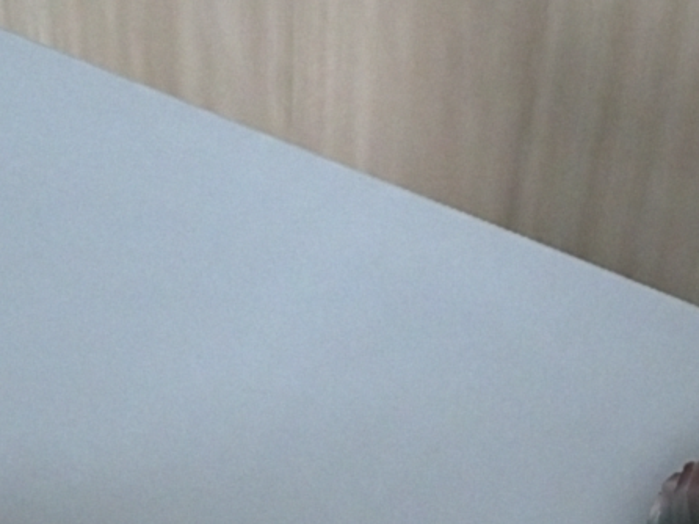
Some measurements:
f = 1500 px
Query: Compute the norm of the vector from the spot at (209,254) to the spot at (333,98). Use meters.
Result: 0.098 m.
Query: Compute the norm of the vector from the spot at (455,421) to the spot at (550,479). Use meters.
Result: 0.007 m.
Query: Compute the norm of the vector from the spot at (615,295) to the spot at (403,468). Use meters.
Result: 0.021 m.
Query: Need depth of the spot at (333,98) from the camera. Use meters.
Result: 0.195 m.
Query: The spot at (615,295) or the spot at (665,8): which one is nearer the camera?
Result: The spot at (615,295).
